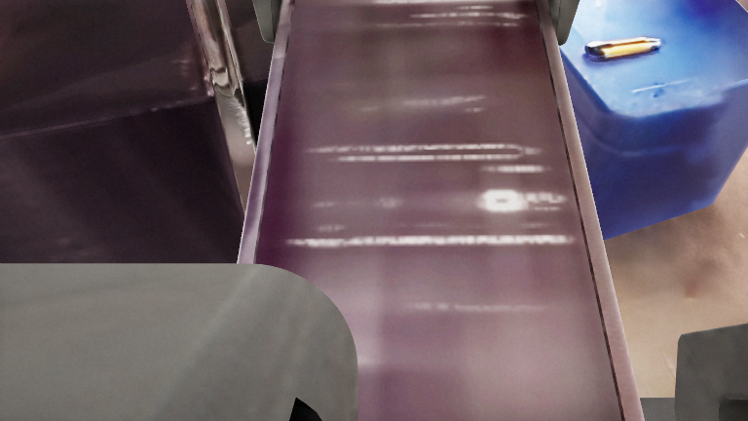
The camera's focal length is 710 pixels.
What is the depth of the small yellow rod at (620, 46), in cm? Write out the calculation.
Physical span ≈ 16.0 cm
Edge pixels: (585, 50), (662, 43)
Span in pixels = √((662 − 585)² + (50 − 43)²) = 77 px
Distance from the camera = focal length × physical span ÷ span in pixels = 710 × 16.0 ÷ 77 = 147.5 cm
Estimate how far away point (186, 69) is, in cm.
27.9
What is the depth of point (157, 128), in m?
0.268
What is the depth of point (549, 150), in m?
0.174
